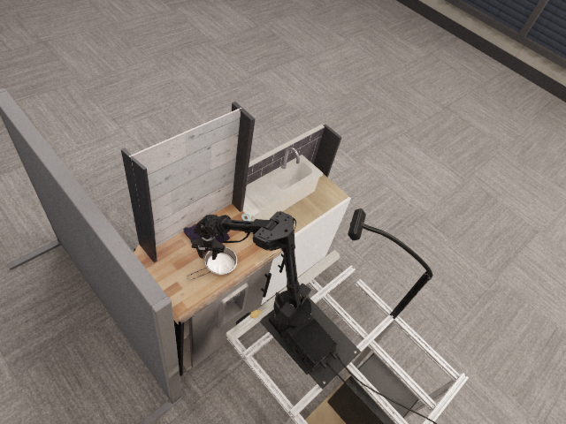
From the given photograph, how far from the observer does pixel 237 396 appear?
1.671m

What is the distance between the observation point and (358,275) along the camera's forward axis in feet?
6.898

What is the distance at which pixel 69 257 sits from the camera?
6.298 feet

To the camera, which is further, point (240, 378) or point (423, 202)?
point (423, 202)

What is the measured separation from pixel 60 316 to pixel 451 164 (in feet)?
7.664

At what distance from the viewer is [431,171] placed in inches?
104.38

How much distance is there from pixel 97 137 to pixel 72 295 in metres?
0.978

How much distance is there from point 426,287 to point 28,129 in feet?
5.941

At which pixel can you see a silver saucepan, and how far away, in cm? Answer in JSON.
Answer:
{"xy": [215, 266], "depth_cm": 132.5}

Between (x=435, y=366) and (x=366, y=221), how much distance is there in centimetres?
80.2

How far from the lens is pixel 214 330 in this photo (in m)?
1.547

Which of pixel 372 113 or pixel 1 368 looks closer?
pixel 1 368

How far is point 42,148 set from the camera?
1204 millimetres

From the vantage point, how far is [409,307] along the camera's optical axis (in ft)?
6.673

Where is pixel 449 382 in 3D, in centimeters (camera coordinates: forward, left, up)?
(128.0, -50.2, -51.5)

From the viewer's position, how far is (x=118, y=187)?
86.62 inches

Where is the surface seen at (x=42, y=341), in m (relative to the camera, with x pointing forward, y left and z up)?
(1.683, 0.950, -0.512)
